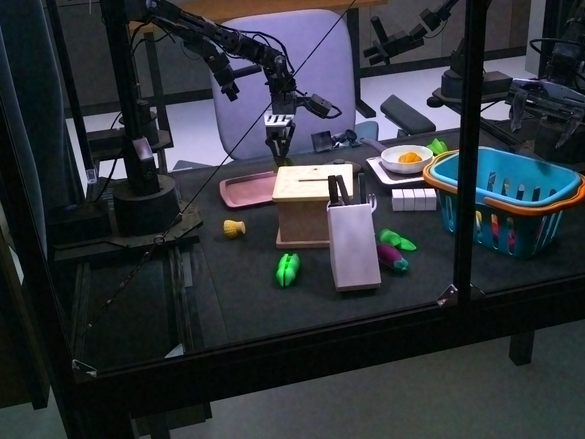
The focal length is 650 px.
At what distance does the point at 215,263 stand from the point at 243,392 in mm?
280

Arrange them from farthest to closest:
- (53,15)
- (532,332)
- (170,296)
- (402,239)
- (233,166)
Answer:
(532,332)
(233,166)
(53,15)
(402,239)
(170,296)

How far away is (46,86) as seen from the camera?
129.9 cm

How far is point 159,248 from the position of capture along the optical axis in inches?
48.92

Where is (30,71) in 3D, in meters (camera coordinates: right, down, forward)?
(-0.506, -0.286, 1.253)

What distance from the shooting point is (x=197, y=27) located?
47.21 inches

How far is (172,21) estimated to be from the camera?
1.153m

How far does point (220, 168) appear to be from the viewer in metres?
1.626

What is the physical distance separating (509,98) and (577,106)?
0.118 meters

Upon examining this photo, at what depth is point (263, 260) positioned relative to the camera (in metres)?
1.214

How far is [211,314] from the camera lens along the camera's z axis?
1076 millimetres

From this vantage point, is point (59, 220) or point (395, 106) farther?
point (395, 106)

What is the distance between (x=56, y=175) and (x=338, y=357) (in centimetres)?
74.2

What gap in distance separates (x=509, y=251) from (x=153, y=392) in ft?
2.170

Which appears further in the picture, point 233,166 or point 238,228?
point 233,166

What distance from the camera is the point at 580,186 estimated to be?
1117 mm

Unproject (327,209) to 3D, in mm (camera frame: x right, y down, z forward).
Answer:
(62, -18, 1169)
